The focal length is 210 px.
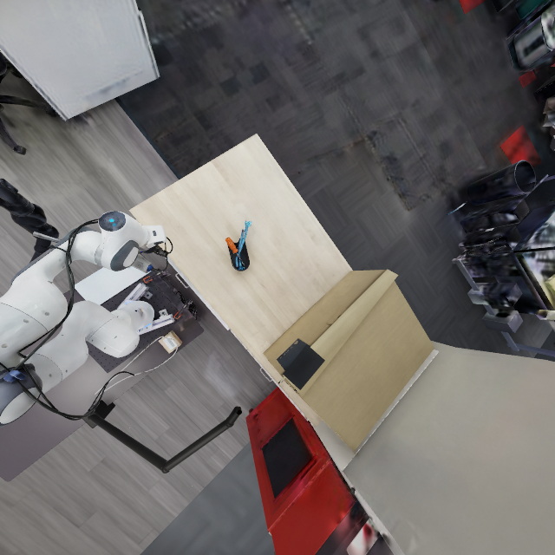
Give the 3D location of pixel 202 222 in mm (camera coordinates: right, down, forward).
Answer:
(-404, -296, 1110)

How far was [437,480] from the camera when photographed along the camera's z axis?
2.487ft

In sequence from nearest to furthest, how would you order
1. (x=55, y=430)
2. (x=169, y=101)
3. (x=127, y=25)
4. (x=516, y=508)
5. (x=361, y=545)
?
(x=516, y=508) < (x=361, y=545) < (x=55, y=430) < (x=127, y=25) < (x=169, y=101)

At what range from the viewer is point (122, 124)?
1.76 m

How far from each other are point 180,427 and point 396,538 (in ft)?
5.74

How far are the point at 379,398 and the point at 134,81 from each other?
9.303 feet

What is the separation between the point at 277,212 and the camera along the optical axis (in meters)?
1.23

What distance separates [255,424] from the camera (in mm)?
1705

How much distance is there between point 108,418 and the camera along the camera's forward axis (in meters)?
1.69

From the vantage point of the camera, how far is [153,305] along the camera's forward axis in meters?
1.15

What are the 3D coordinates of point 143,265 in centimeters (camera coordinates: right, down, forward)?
(-49.0, -4.3, 75.6)

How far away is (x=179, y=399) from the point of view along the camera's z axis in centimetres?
183.4

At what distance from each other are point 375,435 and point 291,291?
828 millimetres

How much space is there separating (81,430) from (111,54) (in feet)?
9.19

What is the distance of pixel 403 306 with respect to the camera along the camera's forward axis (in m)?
1.07

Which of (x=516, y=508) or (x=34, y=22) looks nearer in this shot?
(x=516, y=508)

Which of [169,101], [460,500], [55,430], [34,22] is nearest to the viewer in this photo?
[460,500]

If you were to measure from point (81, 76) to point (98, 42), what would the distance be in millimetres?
255

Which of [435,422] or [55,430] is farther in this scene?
[55,430]

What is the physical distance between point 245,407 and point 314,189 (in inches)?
91.73

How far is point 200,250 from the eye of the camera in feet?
3.62

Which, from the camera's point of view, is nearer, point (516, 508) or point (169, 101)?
point (516, 508)

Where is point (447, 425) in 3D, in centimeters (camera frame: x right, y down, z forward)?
(71.8, 62.3, 87.0)
